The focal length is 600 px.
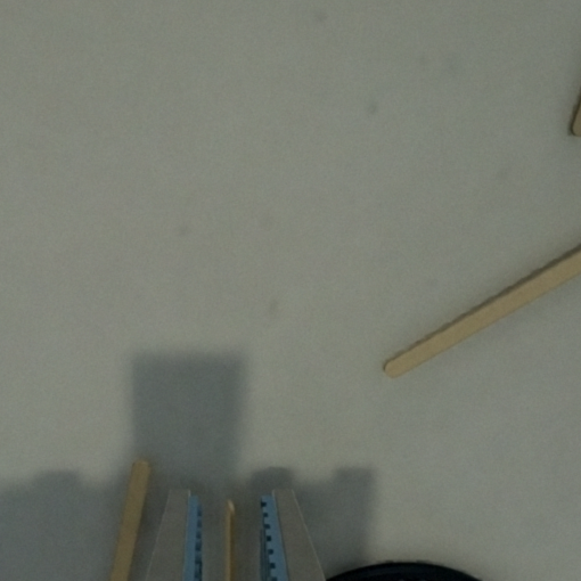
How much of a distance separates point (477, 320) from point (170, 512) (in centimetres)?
8.6

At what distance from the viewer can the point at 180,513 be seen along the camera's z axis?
0.450ft

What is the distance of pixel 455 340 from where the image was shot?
154 mm

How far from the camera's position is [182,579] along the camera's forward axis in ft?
0.39

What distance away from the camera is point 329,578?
0.573ft

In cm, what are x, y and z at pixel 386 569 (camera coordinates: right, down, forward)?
(2.5, 7.6, 17.3)

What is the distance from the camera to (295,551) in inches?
5.02

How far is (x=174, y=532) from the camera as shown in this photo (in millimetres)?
130

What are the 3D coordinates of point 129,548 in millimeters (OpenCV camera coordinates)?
(-44, 69, 161)

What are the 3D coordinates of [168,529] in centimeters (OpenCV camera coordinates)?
(-2.8, 5.2, 13.1)

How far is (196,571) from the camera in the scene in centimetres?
12.4

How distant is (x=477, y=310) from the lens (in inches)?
5.99

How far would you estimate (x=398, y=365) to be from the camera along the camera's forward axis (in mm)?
154
